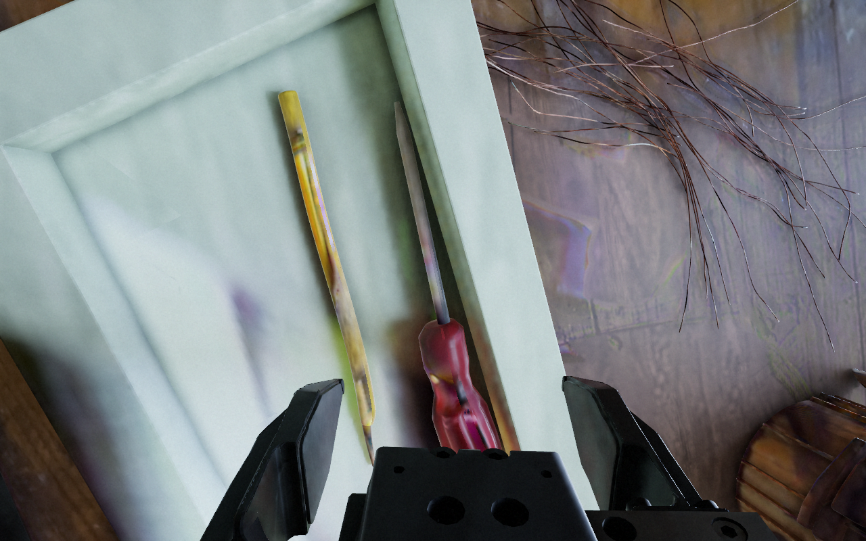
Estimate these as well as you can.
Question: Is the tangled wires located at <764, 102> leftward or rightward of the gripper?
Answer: Right

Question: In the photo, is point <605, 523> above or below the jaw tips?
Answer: Below

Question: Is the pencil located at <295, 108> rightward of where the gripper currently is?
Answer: No

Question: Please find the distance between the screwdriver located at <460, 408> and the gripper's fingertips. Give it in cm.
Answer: 4.3 centimeters

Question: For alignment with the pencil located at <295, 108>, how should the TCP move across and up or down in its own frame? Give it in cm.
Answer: Left by 6.1 centimeters, then up by 9.3 centimeters

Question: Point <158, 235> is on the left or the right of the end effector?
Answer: Left

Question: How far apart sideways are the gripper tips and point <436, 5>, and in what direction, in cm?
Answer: Left by 0.5 centimeters

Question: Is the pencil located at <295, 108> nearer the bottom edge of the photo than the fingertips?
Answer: No

